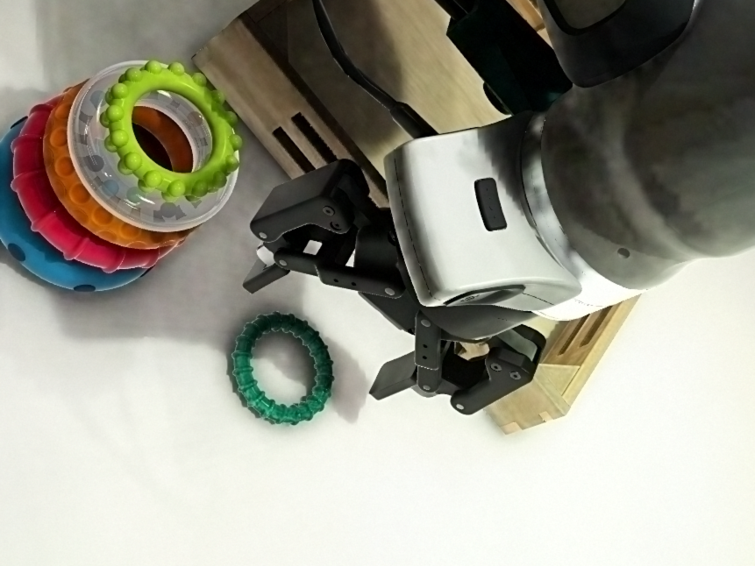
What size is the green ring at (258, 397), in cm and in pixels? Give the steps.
Actual size ≈ 6.1 cm
Edges: (265, 315), (300, 421)
Apparent size = sqrt((300 - 265)^2 + (421 - 315)^2) = 112 px
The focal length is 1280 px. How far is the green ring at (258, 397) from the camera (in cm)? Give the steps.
Depth = focal length * actual size / apparent size = 1280 * 6.1 / 112 = 69.7 cm
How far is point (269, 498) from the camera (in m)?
0.675
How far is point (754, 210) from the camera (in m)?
0.451
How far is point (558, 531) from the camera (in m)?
0.799
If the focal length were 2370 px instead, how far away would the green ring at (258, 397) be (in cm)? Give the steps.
Depth = focal length * actual size / apparent size = 2370 * 6.1 / 112 = 129.1 cm
